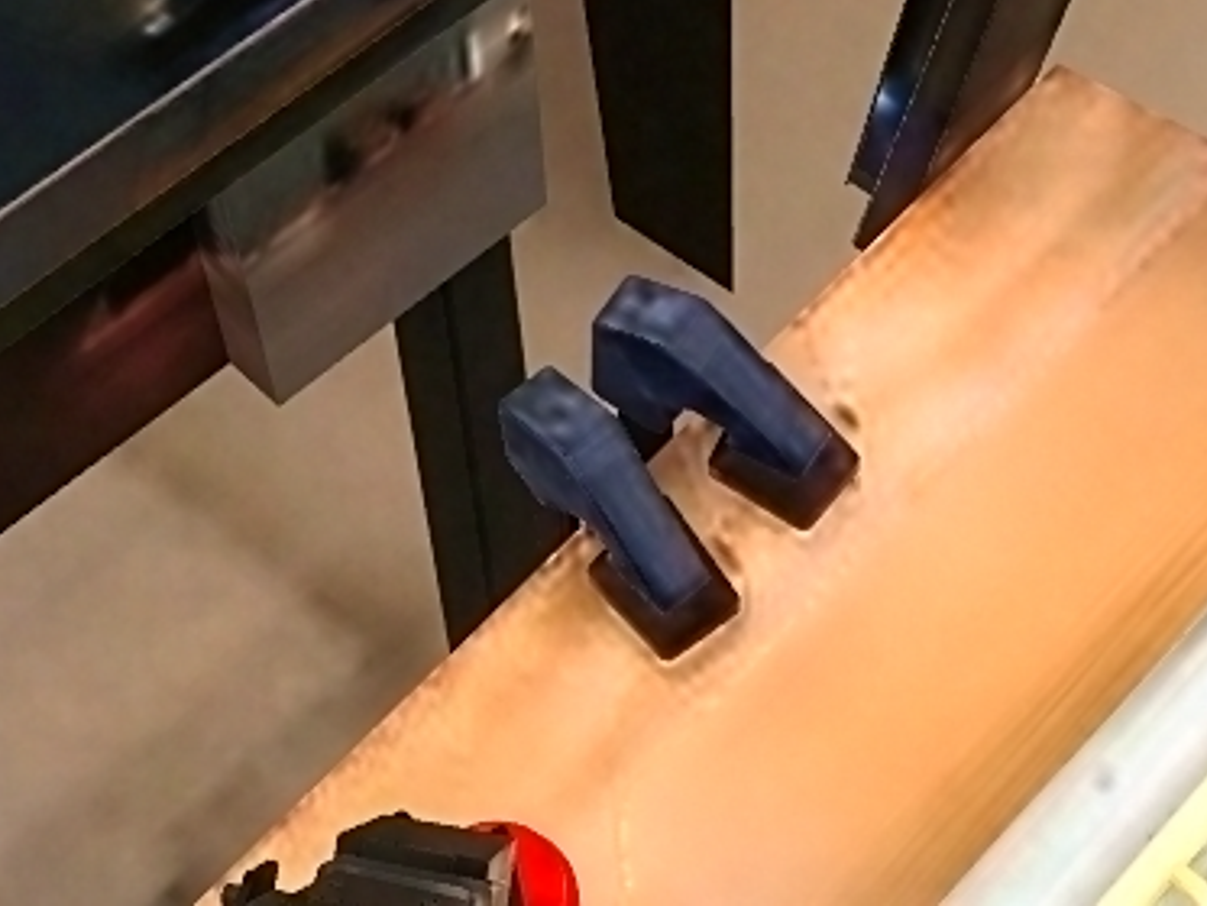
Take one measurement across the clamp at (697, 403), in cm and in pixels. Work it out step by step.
True span ≈ 7.7 cm
Edge pixels: (601, 307), (815, 520)
Span in pixels = √((815 - 601)² + (520 - 307)²) = 302 px
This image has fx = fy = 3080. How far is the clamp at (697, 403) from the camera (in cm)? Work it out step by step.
Depth = focal length · true span / span in pixels = 3080 · 7.7 / 302 = 78.5 cm
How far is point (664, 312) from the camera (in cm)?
79.6
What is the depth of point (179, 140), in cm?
100.4
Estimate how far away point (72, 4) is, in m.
1.017
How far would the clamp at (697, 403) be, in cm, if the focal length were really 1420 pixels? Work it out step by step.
Depth = focal length · true span / span in pixels = 1420 · 7.7 / 302 = 36.2 cm
